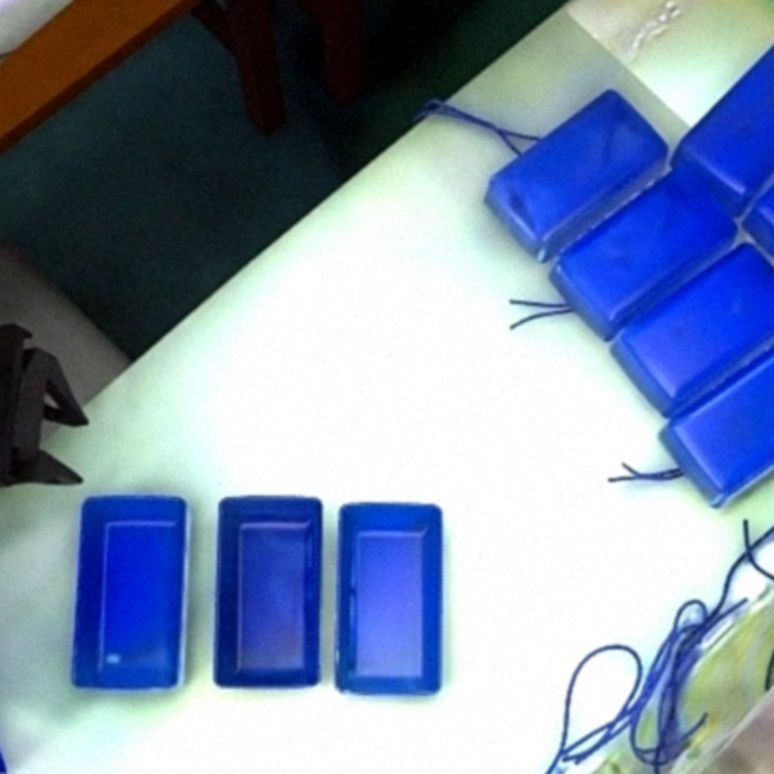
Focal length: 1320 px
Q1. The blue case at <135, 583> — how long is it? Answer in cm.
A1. 14.3 cm.

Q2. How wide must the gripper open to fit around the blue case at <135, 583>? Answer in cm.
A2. 8.0 cm.

